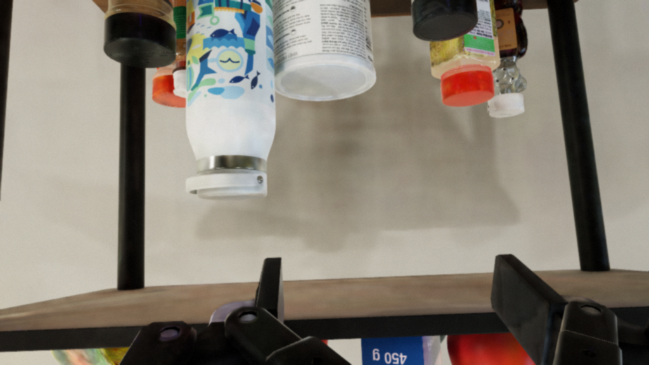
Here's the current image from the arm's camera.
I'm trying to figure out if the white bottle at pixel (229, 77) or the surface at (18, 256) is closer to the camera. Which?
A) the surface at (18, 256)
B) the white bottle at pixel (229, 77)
B) the white bottle at pixel (229, 77)
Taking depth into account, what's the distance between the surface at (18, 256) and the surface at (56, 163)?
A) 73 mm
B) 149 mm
B) 149 mm
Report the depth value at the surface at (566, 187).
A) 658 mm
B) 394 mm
A) 658 mm
